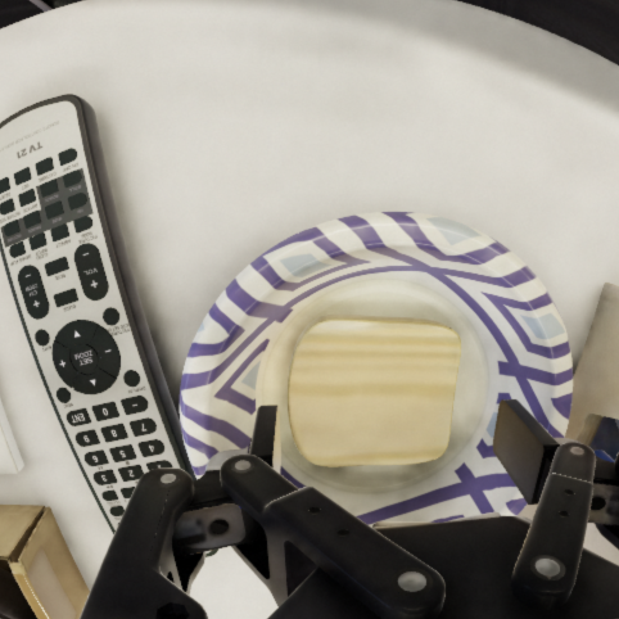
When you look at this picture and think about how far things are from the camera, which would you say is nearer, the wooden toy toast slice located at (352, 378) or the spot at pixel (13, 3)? The wooden toy toast slice located at (352, 378), it seems.
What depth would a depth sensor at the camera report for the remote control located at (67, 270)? The camera is 15.9 centimetres from the remote control located at (67, 270).
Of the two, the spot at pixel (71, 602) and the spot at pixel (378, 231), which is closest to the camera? The spot at pixel (378, 231) sits closer.
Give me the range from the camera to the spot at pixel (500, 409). Approximately 15.5 centimetres.
